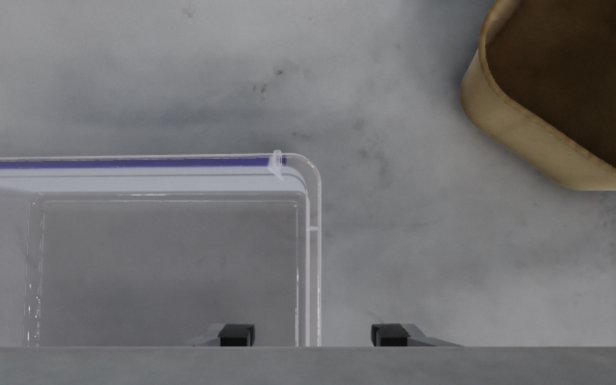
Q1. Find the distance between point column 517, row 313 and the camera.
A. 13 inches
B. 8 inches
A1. B

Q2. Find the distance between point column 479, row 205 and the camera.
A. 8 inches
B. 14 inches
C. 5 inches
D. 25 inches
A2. A

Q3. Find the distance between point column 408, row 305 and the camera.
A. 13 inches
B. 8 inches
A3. B

